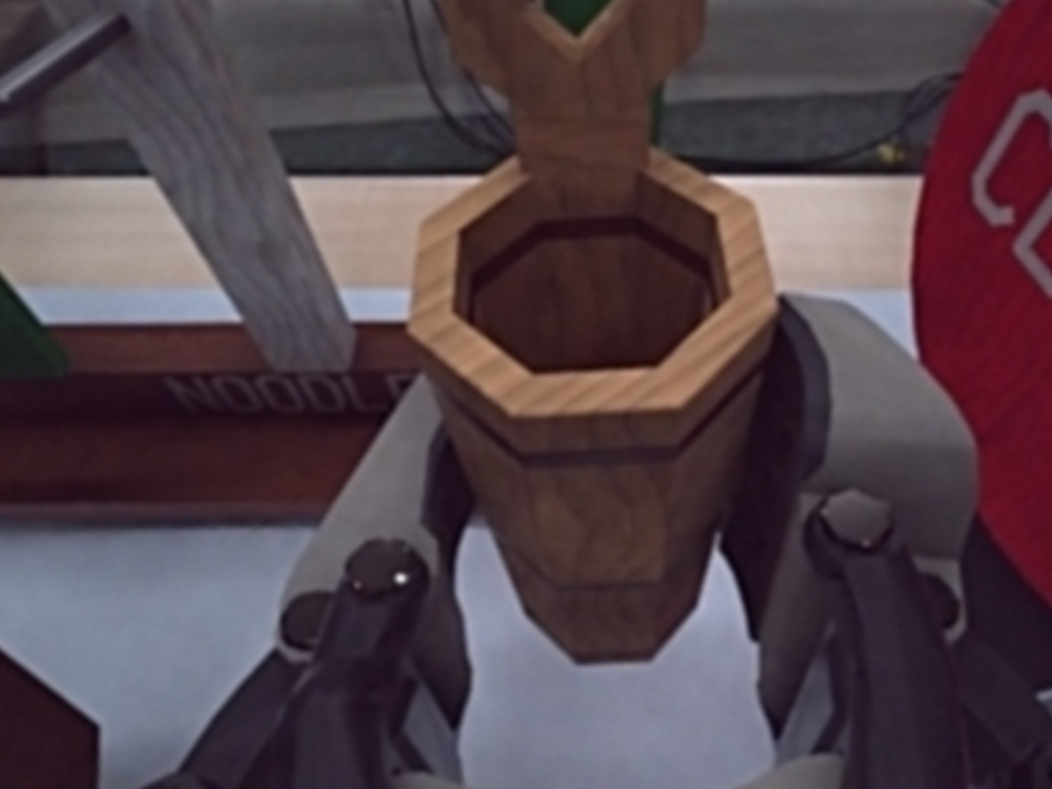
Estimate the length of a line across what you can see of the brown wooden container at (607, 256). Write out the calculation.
Real size ≈ 4.2 cm
Edge pixels: (416, 256), (768, 256)
Size in the image = 768 − 416 = 352 px
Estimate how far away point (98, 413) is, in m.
0.270
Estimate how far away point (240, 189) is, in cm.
18.3
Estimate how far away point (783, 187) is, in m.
0.396
